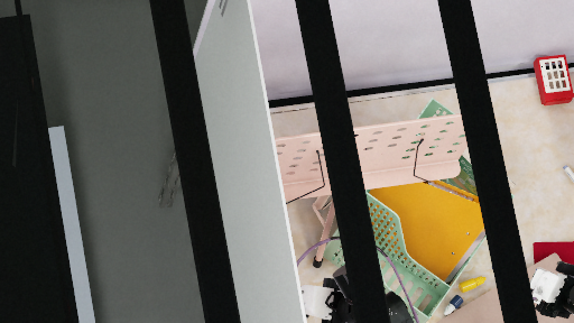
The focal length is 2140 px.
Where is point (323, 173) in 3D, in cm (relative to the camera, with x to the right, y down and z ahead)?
(6.8, 2.2, 398.2)

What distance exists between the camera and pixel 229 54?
12.508 ft

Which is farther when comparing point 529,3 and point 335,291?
point 529,3

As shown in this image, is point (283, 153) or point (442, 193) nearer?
point (283, 153)

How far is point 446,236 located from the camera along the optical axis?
430.5cm

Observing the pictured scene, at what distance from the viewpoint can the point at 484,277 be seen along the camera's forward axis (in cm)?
445.1

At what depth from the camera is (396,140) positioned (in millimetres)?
3875

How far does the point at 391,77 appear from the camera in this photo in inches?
180.24

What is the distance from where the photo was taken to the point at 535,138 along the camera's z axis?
456.4 cm

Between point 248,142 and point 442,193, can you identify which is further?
point 442,193

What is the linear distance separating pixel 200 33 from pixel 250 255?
464 millimetres

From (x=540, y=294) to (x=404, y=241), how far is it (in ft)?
1.037

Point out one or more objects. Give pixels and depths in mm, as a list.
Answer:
- pink stand (385, 171): 4036 mm
- red box (568, 95): 4564 mm

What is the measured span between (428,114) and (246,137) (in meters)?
0.695

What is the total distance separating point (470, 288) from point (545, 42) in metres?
0.548

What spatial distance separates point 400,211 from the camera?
4290mm

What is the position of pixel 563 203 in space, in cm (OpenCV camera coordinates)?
(58.6, 8.9, 453.4)

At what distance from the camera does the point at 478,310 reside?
443.0 centimetres
